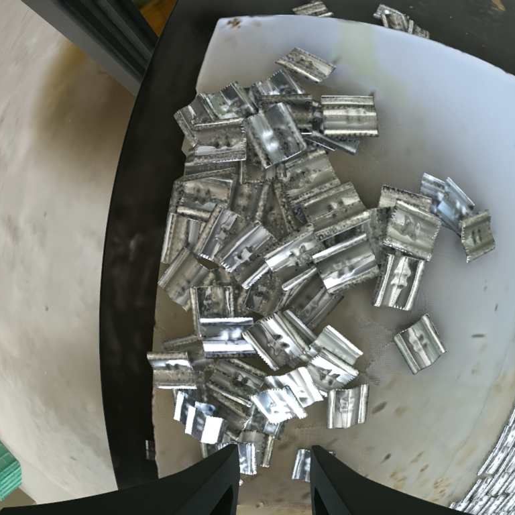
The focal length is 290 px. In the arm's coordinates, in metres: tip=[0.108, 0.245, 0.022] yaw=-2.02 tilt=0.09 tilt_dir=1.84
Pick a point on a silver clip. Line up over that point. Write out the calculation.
Silver clip: at (408, 270)
Going straight down, the gripper lands at: (278, 432)
Offset right in the image ≈ 0.041 m
Offset up in the image ≈ 0.062 m
Image right, in the arm's axes = (cos(yaw), sin(yaw)) = (cos(-2.02), sin(-2.02)) = (-0.434, -0.901)
Image up, in the arm's axes = (-sin(yaw), cos(yaw)) = (0.901, -0.434)
Move = offset right × image right + offset up × image up = 0.041 × (-0.434, -0.901) + 0.062 × (0.901, -0.434) = (0.038, -0.064) m
Target = tip + move = (0.108, 0.245) + (0.038, -0.064) = (0.146, 0.181) m
Length of the move = √(0.038² + (-0.064)²) = 0.074 m
Lined up before the move (within 0.02 m)? 0.074 ≥ 0.02, so no
